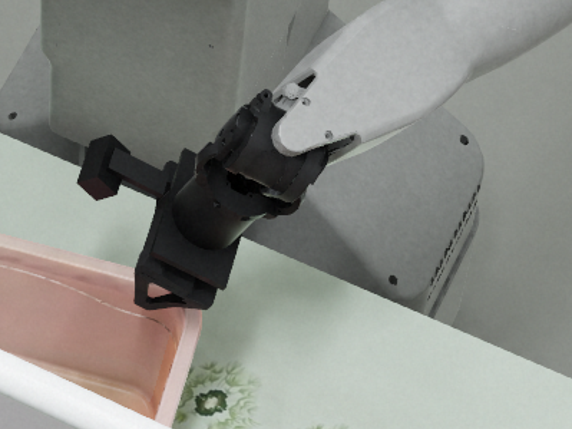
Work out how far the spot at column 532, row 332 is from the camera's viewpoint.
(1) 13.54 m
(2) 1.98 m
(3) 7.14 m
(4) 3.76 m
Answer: (4) 3.76 m
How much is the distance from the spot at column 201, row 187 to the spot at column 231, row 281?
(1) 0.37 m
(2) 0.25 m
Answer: (1) 0.37 m
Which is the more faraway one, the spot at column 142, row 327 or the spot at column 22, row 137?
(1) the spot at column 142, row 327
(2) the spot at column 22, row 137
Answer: (2) the spot at column 22, row 137
